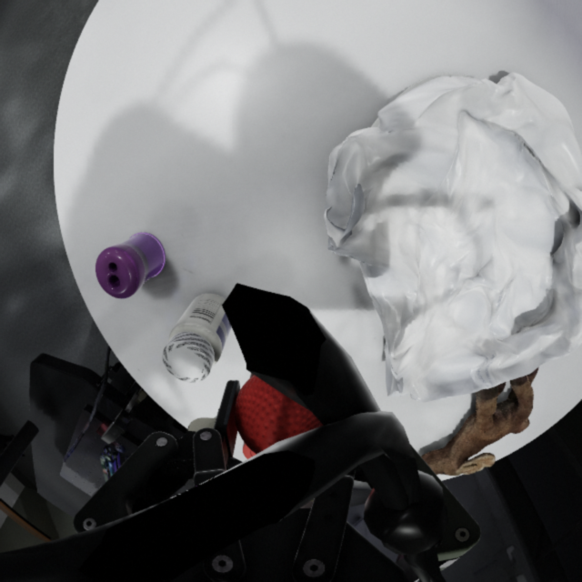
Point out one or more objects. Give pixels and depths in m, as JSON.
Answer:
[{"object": "purple pencil sharpener", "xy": [155, 250], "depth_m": 0.244}, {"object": "brown plush animal", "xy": [468, 442], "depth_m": 0.316}, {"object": "white plastic bag", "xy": [499, 255], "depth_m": 0.242}]

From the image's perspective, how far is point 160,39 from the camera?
0.585 feet

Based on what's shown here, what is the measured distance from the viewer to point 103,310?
0.944 feet

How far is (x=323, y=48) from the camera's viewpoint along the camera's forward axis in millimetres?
186

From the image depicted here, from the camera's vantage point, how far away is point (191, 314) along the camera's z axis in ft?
0.767

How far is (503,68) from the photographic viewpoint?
0.175 meters

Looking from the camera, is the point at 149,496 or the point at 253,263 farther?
the point at 253,263

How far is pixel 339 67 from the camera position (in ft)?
0.635

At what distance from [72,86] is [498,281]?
486 mm

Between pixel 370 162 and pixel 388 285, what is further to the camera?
pixel 388 285

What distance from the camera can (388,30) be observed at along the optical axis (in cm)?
17.5

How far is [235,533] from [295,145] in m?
0.250

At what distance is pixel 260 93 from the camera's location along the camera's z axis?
0.671 ft

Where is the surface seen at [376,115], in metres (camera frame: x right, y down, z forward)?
(0.072, -0.149, 0.209)

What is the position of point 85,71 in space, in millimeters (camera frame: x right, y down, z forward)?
(-209, -223, 183)

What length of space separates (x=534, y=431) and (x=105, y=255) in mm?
715

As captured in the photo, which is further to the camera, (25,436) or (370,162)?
(25,436)

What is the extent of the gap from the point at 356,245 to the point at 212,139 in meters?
0.151
